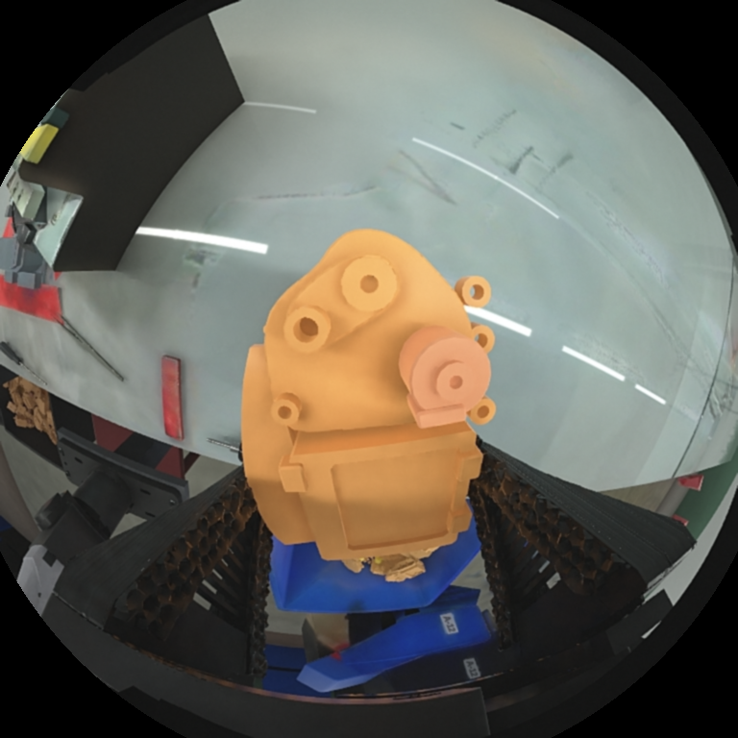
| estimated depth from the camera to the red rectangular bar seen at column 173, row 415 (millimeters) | 216 |
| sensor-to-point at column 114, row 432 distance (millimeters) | 506 |
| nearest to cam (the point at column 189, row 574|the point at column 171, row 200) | point at column 189, row 574 |
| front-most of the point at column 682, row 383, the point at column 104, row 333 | point at column 104, row 333 |
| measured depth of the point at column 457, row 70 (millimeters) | 157 |
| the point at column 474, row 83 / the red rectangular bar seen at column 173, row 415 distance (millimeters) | 434 |
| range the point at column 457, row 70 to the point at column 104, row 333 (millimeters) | 430 |
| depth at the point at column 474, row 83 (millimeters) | 163 |
